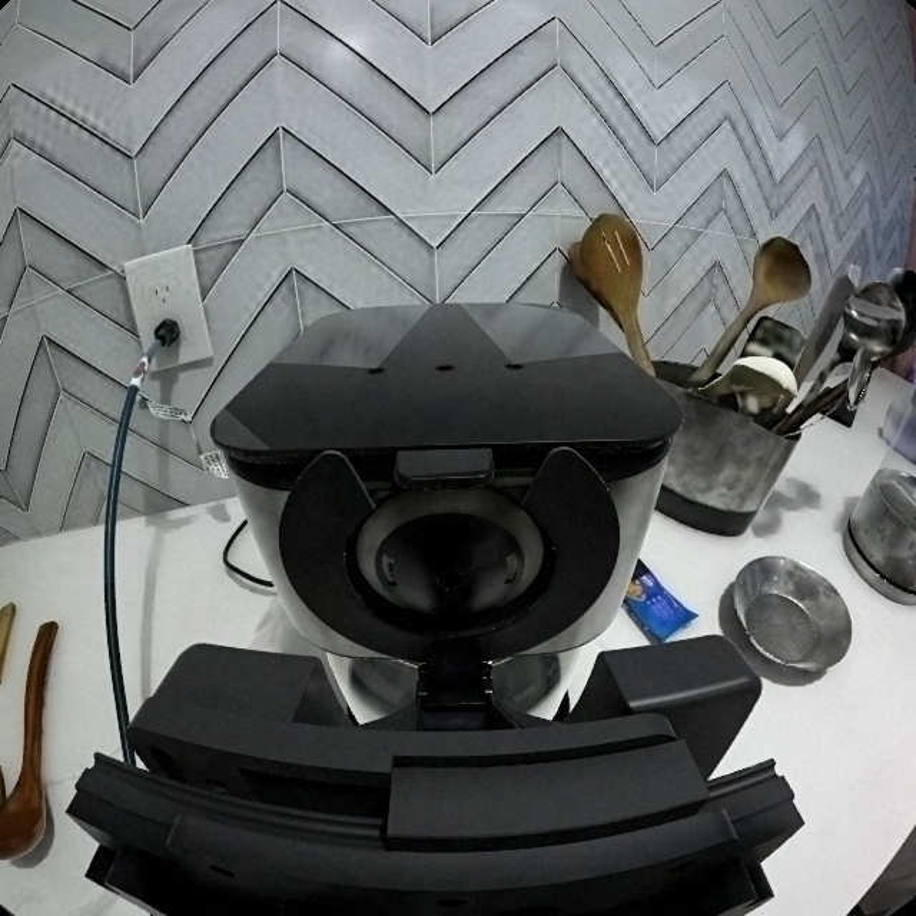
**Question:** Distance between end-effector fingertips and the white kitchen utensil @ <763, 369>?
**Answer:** 38.1 centimeters.

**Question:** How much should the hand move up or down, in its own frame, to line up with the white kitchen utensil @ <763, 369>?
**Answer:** 10.3 centimeters up.

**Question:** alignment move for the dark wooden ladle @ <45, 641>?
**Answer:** 41.1 centimeters to the left and 13.1 centimeters down.

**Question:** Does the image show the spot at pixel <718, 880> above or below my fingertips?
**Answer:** Below.

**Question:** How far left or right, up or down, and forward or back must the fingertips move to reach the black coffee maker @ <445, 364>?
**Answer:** 0.1 centimeters to the left, 11.6 centimeters up and 3.6 centimeters forward.

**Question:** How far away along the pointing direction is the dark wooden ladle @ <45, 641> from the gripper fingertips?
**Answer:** 10.6 centimeters.

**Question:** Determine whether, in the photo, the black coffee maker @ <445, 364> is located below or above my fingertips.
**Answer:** Above.

